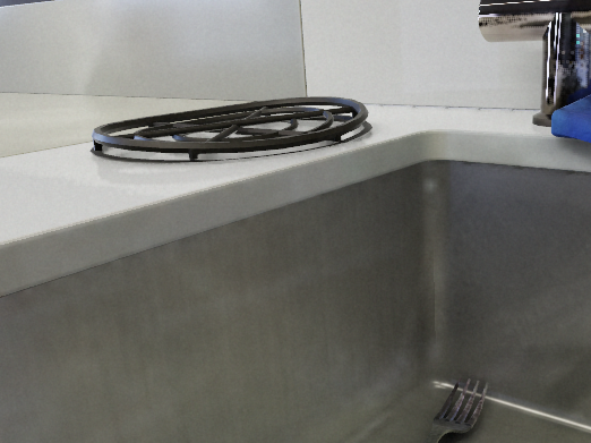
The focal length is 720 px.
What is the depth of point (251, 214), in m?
0.333
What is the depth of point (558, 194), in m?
0.402
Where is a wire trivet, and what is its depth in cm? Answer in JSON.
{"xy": [195, 144], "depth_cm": 36.8}
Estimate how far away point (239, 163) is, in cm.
36.1
